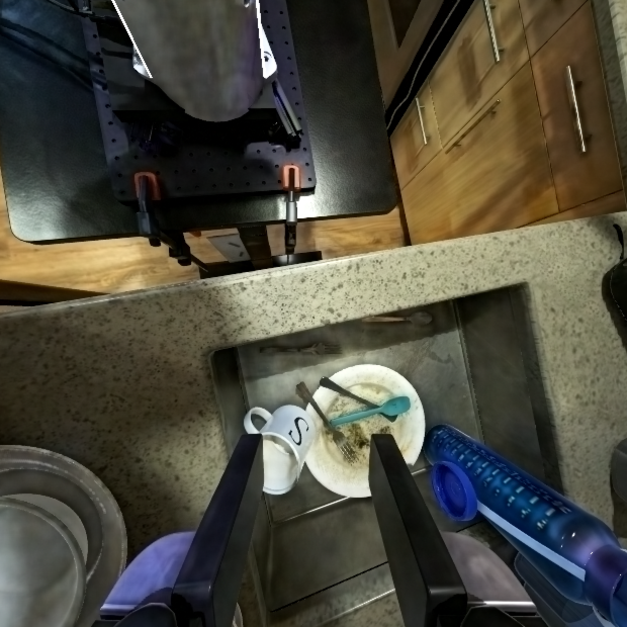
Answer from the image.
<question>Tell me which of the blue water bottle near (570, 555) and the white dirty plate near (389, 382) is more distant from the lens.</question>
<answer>the white dirty plate</answer>
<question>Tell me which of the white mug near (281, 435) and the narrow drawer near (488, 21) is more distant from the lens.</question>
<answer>the narrow drawer</answer>
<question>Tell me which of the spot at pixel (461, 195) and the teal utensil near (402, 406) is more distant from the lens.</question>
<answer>the spot at pixel (461, 195)</answer>
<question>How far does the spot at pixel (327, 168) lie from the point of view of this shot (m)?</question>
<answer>The camera is 0.362 m from the spot at pixel (327, 168).</answer>
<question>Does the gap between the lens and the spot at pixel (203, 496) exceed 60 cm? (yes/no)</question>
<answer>No</answer>
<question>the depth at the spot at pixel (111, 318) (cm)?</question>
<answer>Approximately 24.8 cm.</answer>
